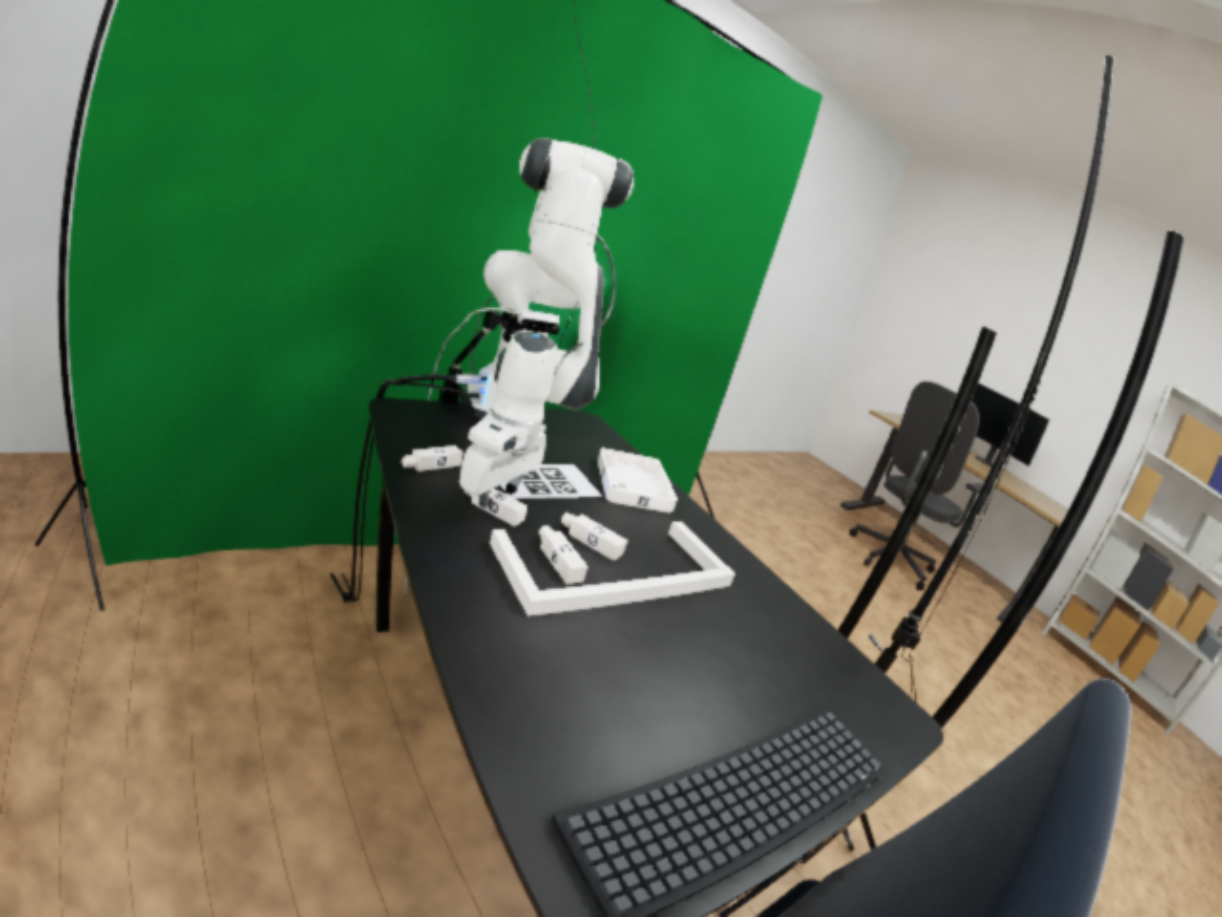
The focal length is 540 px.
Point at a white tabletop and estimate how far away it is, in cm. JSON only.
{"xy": [625, 472], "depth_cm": 125.5}
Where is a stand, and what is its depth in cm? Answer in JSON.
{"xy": [905, 629], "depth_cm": 94.9}
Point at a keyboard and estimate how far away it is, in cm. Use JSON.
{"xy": [787, 782], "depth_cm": 53.0}
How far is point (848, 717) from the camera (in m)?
0.68
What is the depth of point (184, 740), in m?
0.90
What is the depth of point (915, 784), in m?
1.39
